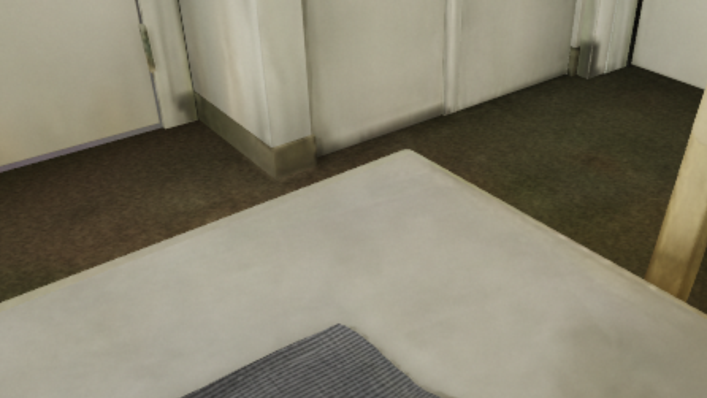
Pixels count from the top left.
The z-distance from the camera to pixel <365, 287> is 0.45 m.
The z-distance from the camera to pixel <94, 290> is 0.46 m.
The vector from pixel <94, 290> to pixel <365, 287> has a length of 0.17 m.
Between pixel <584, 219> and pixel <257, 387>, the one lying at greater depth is pixel <584, 219>.
